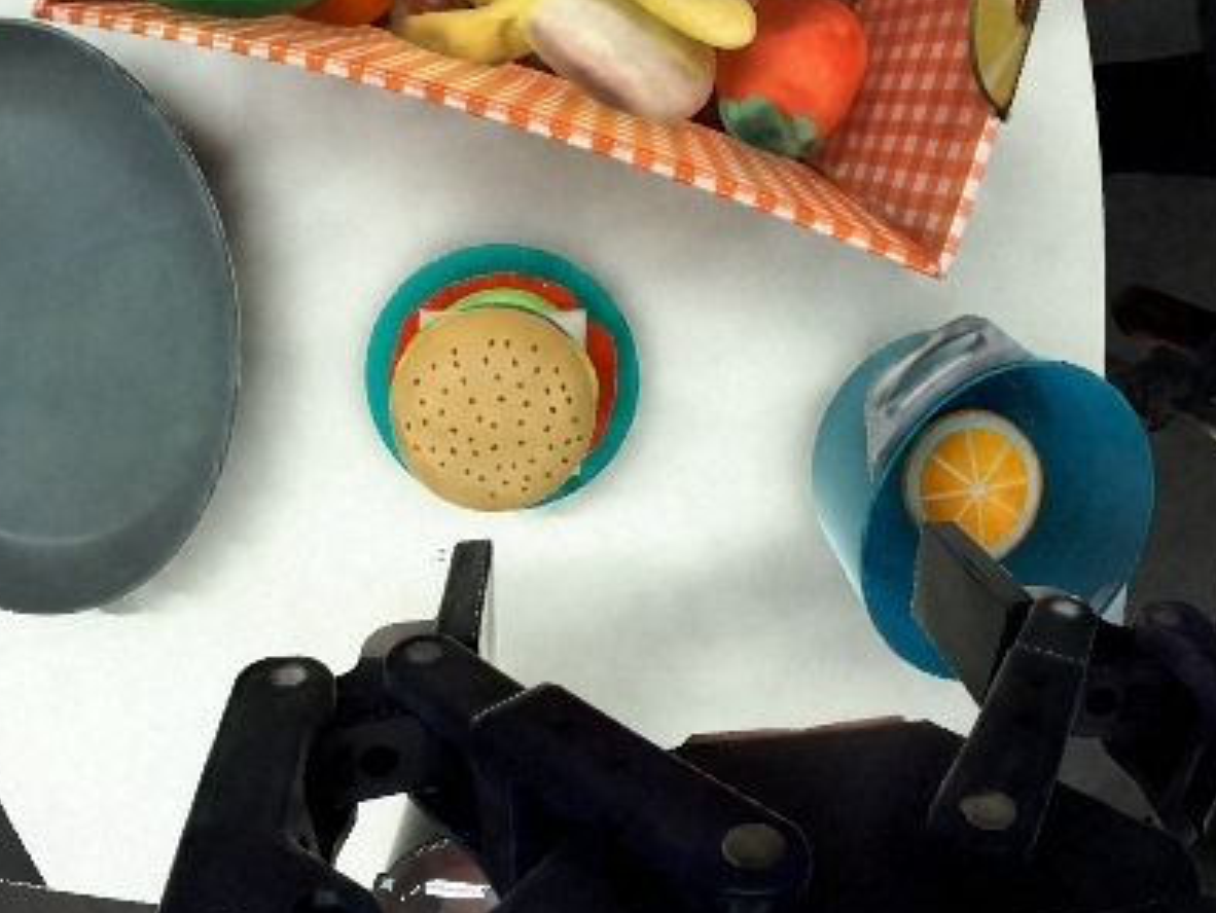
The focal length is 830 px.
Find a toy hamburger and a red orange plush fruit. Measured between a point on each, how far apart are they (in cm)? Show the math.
Toy hamburger: at (479, 374), depth: about 24.3 cm
Red orange plush fruit: at (816, 72), depth: about 21.6 cm
Offset across the image: about 13.0 cm
Depth offset = 24.3 - 21.6 = 2.7 cm
Distance = sqrt(offset across the image^2 + depth offset^2) = sqrt(13.0^2 + 2.7^2) = 13.3 cm
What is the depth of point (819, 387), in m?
0.308
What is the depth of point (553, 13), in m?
0.216
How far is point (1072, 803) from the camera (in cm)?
7.6
